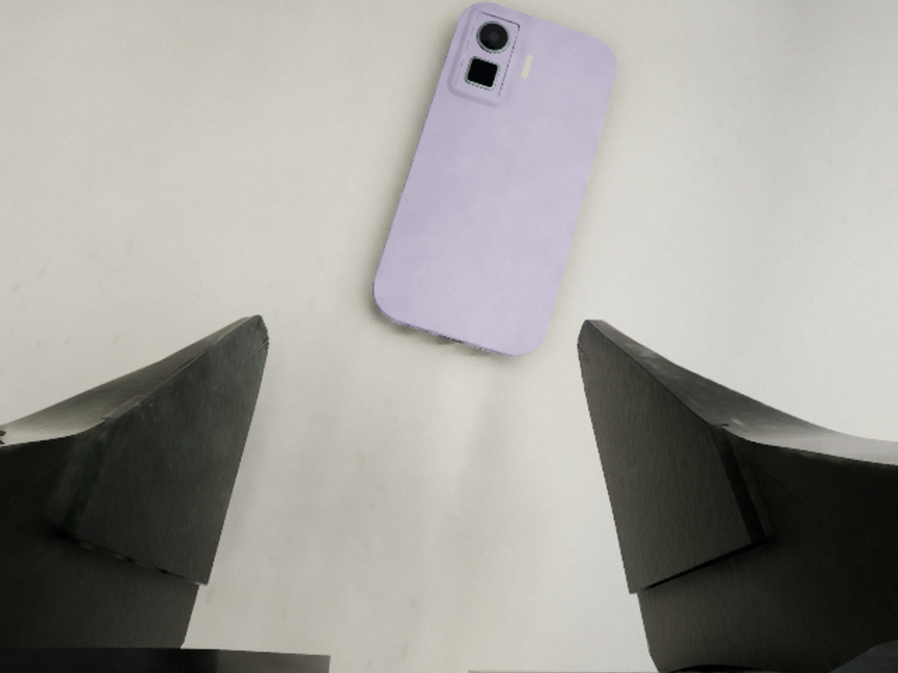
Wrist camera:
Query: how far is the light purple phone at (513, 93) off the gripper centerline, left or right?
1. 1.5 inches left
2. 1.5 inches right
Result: 2.
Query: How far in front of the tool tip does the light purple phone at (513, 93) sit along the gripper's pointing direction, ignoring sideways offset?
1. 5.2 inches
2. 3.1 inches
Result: 1.
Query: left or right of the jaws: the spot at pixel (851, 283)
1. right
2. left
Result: 1.
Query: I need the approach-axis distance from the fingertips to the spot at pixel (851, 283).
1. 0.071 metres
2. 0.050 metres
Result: 1.
